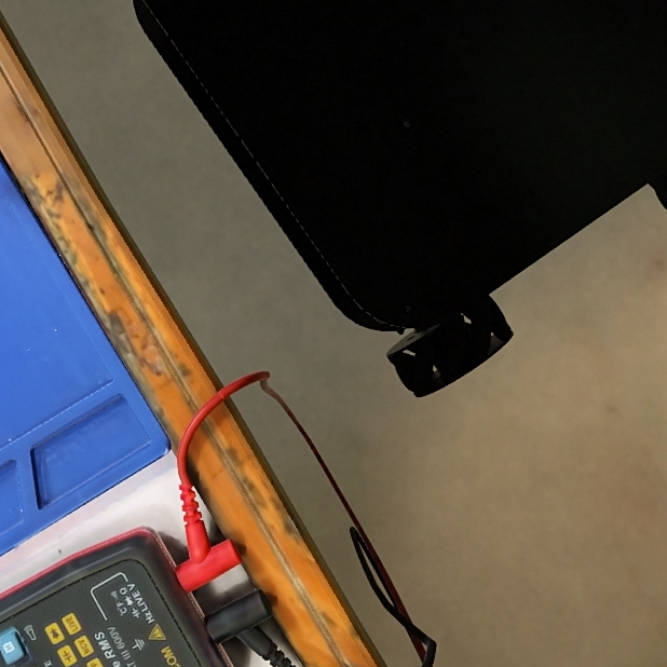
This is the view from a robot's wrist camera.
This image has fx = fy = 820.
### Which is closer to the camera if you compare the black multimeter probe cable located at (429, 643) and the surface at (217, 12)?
I'd say the black multimeter probe cable located at (429, 643).

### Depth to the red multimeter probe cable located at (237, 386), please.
Close to 27.5cm.

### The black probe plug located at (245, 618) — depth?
It's roughly 26.6cm from the lens.

